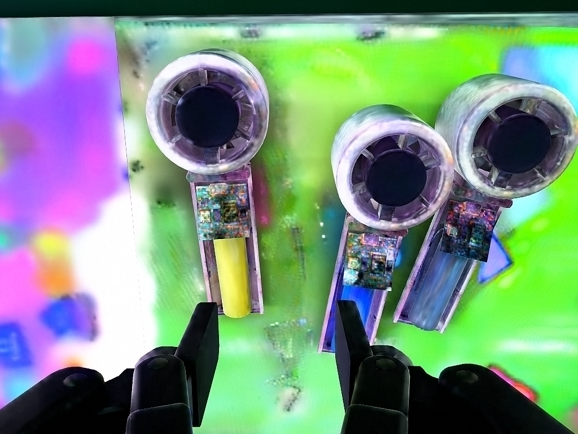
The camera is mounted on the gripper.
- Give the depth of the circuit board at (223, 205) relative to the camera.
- 25.6 centimetres
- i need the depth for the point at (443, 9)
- 27.4 centimetres
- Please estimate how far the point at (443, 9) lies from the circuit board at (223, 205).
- 17.5 centimetres
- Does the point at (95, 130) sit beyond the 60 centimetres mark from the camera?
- no
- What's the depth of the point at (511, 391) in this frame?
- 10.2 centimetres
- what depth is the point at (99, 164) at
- 28.3 centimetres
